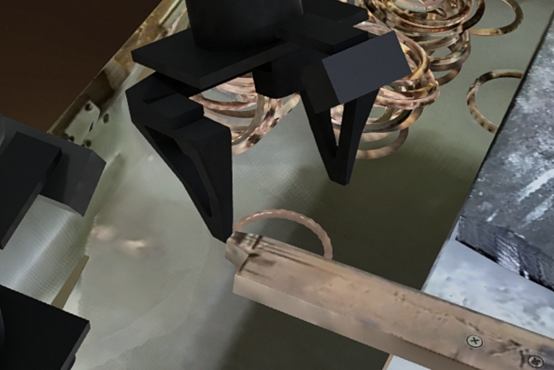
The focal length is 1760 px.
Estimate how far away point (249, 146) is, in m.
0.978
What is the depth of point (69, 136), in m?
0.946
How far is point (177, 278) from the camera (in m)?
0.917
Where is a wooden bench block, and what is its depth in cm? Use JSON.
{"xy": [346, 295], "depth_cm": 77.4}
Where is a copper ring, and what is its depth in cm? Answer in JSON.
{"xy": [272, 212], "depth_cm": 95.1}
